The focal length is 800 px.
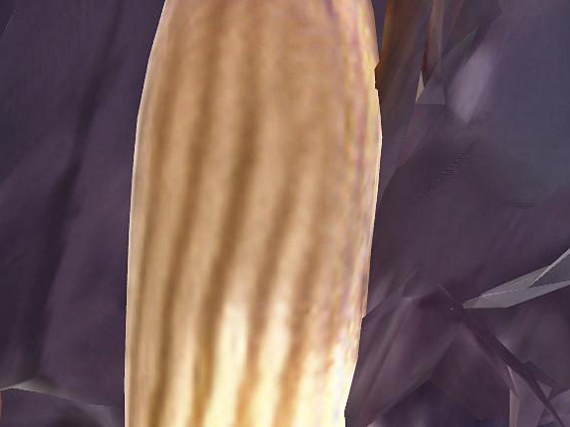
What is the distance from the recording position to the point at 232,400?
0.153 meters

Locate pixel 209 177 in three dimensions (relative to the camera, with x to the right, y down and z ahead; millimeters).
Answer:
(-13, -6, 140)

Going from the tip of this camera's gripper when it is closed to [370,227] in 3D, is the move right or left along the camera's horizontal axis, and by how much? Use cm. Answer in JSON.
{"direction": "right", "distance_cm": 2.6}

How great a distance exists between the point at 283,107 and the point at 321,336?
0.149 feet

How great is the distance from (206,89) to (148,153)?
0.059 feet

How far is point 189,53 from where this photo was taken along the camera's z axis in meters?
0.137

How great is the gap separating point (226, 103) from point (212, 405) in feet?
0.191

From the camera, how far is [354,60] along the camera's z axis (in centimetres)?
13.9

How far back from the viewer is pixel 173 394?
15.6 cm

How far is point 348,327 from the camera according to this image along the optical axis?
15.8 cm

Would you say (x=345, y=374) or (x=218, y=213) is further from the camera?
(x=345, y=374)

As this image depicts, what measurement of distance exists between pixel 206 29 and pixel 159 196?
0.031 m

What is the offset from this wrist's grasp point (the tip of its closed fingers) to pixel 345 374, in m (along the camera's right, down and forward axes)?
(0.022, -0.013, 0.002)

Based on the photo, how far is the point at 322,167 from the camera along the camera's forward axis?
0.459ft

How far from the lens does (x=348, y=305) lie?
0.156 meters

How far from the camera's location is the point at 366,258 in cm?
15.9

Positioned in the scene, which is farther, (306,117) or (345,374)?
(345,374)

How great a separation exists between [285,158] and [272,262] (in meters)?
0.019

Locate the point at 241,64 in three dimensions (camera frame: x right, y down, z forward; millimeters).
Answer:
(-7, -25, 136)

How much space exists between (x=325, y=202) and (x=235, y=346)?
32 mm

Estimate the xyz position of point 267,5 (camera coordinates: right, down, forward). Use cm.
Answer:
(-0.3, -3.4, 13.3)

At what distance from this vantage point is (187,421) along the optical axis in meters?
0.157

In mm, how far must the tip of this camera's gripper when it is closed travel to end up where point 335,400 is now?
21
